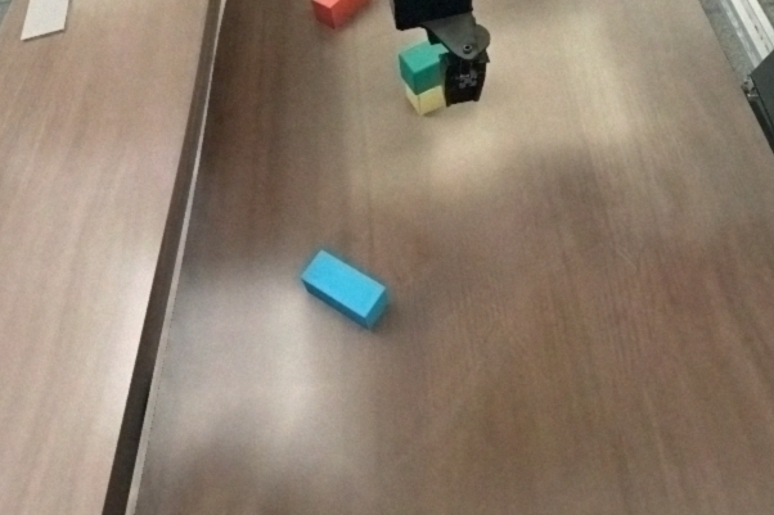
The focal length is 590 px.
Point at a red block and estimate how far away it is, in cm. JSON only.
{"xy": [343, 5], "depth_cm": 61.1}
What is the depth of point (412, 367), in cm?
41.4
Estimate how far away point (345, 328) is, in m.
0.441
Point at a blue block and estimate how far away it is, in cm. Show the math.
Pixel: (351, 299)
Edges: (309, 265), (381, 312)
Span in pixels = sqrt((381 - 309)^2 + (312 - 265)^2) = 86 px
Physical span ≈ 6.4 cm
Distance = focal length * physical span / span in pixels = 590 * 6.4 / 86 = 43.9 cm
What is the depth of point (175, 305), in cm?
48.1
